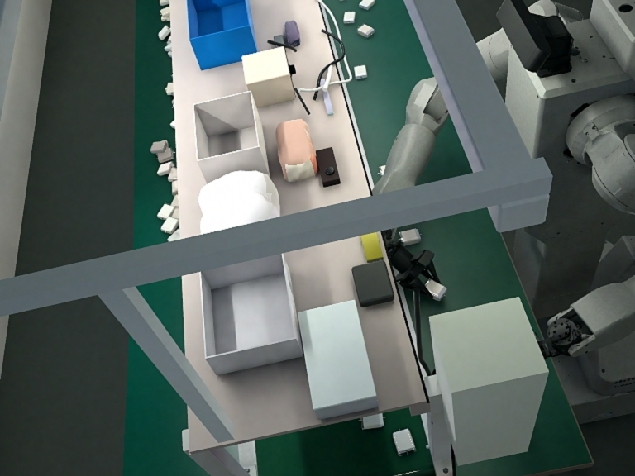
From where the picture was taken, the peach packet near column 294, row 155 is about 1.5 m away.
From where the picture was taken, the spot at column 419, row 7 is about 1.0 m away.
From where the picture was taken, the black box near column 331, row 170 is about 1.5 m away.
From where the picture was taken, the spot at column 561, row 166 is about 1.4 m away.
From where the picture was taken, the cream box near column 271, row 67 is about 1.7 m away.
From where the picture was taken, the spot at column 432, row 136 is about 1.8 m away.
